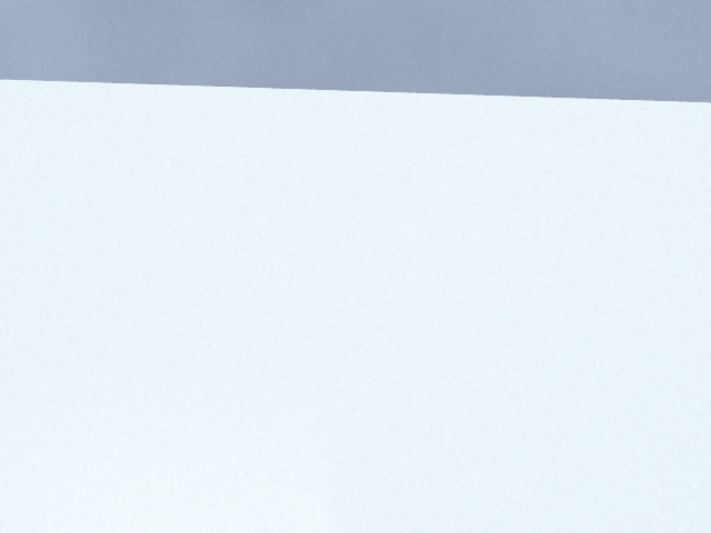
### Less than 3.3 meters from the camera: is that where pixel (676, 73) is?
Yep

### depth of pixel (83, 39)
Approx. 1.61 meters

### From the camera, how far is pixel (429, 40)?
Approx. 1.50 meters

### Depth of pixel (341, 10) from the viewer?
Approx. 1.51 meters

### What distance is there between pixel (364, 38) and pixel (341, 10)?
Approx. 0.03 meters

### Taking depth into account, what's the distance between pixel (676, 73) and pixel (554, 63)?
Approx. 0.10 meters

